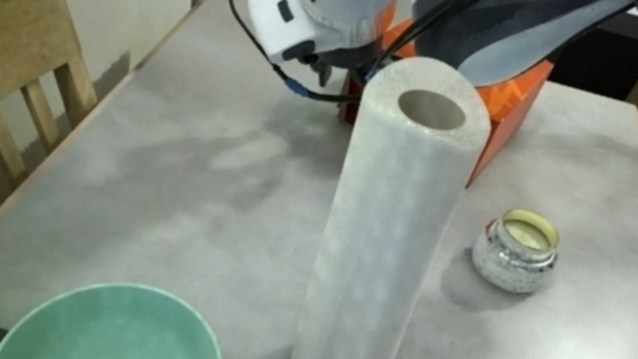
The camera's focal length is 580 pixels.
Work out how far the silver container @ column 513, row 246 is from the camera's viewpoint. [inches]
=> 22.8 inches
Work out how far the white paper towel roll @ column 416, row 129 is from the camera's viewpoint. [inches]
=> 11.6 inches
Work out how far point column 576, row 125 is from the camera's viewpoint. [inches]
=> 35.4 inches
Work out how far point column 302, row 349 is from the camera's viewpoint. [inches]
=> 17.6 inches
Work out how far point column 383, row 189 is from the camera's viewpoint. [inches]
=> 12.7 inches
